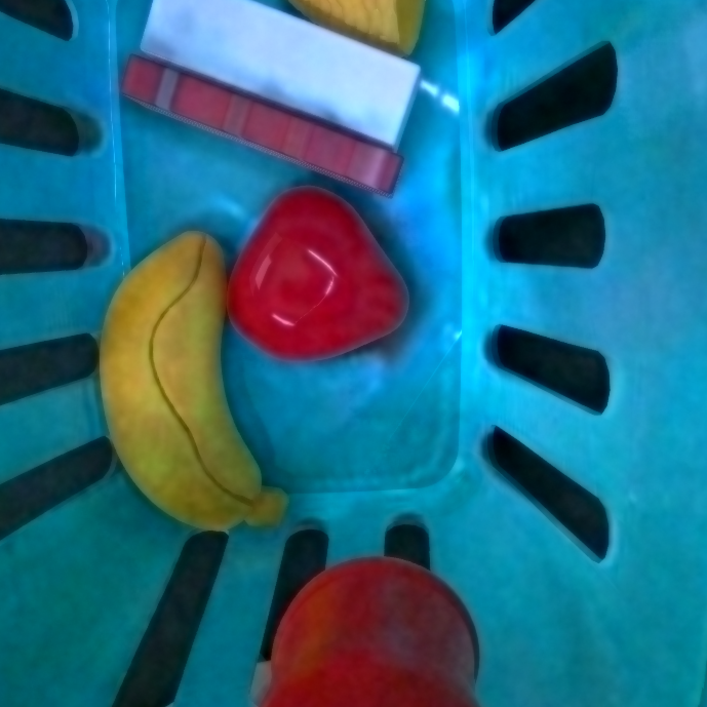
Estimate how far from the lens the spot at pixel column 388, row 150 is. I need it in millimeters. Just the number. 218
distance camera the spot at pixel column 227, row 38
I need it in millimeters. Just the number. 204
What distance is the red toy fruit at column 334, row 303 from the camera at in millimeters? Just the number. 223
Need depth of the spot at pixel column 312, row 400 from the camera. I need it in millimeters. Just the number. 249
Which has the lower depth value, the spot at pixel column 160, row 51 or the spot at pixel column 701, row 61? spot at pixel column 701, row 61
